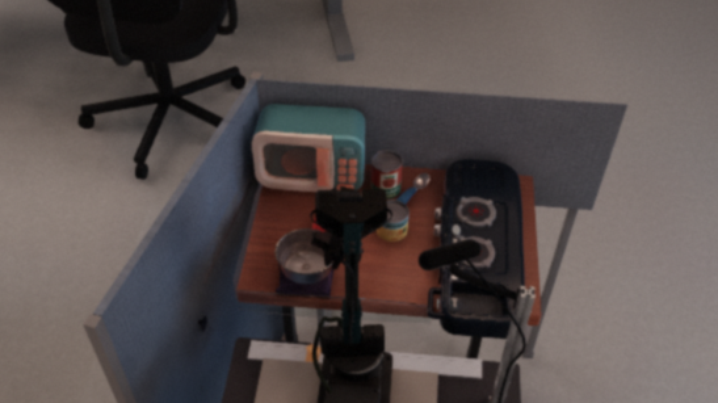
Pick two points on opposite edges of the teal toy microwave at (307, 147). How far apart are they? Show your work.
Real size ~ 23.2 cm
Edge pixels: (252, 145), (364, 151)
Size in pixels = sqrt((364 - 252)**2 + (151 - 145)**2) = 112 px
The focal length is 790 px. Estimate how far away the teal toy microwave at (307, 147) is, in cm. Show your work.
Distance = focal length * real size / size in pixels = 790 * 23.2 / 112 = 163.6 cm
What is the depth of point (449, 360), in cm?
146.5
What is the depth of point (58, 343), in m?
2.346
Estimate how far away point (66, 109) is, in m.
3.010
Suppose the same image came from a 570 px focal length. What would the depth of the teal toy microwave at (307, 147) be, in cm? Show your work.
Distance = focal length * real size / size in pixels = 570 * 23.2 / 112 = 118.1 cm
